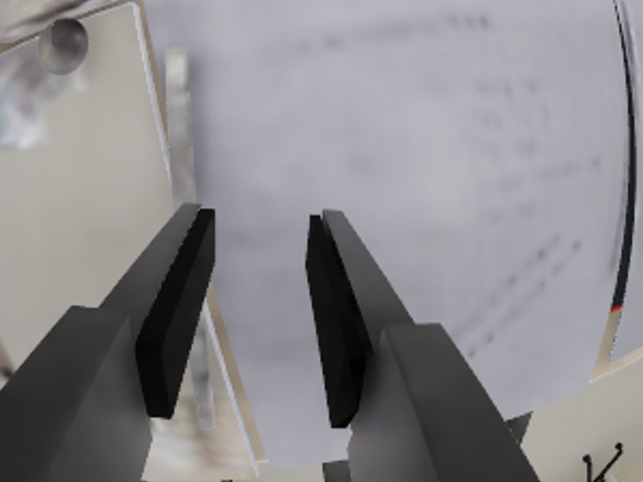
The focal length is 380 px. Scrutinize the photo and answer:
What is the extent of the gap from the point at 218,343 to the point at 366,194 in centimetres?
8.3

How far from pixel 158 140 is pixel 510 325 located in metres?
0.171

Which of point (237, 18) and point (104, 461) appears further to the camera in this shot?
point (237, 18)

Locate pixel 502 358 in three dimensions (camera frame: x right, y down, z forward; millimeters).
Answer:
(92, 58, 173)

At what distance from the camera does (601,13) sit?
0.401 feet

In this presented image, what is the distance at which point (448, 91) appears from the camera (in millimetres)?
126

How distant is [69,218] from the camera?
119 mm

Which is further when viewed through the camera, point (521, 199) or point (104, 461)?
point (521, 199)

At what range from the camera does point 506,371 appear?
0.177 m

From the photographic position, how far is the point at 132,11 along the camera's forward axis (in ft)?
0.326

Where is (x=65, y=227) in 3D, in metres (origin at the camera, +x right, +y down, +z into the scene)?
(-0.095, -0.005, 0.120)

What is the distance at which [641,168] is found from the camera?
0.489ft

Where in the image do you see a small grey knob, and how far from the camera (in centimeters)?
(61, 35), 8.6 centimeters

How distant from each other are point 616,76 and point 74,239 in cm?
24.6

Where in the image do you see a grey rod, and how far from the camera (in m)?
(183, 145), 0.111 m

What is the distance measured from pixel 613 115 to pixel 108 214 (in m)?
0.222

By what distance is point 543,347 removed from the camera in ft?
0.578

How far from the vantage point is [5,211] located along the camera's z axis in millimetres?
114

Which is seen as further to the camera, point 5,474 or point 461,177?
point 461,177
